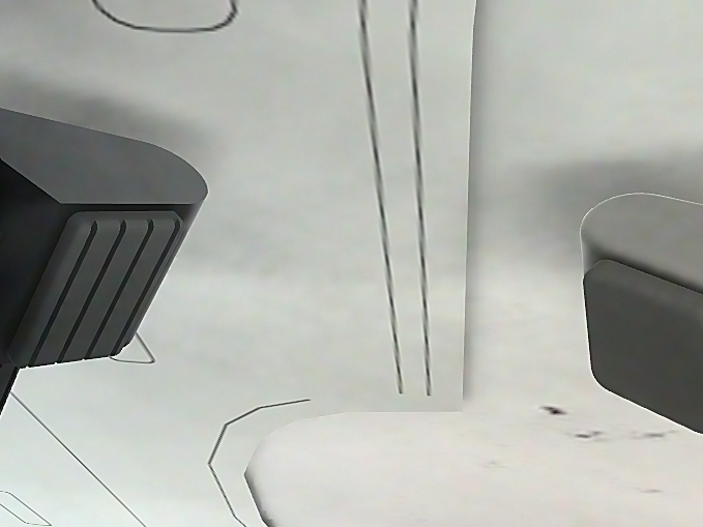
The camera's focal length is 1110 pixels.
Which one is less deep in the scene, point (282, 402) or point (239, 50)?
Point (239, 50) is the nearer one.
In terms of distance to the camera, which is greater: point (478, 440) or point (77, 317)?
Point (478, 440) is more distant.
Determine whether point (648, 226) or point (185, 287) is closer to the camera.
It looks like point (648, 226) is nearer.
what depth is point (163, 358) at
Depth: 239 mm.
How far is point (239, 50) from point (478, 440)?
The distance is about 154 mm.
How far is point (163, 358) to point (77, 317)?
roughly 117 mm
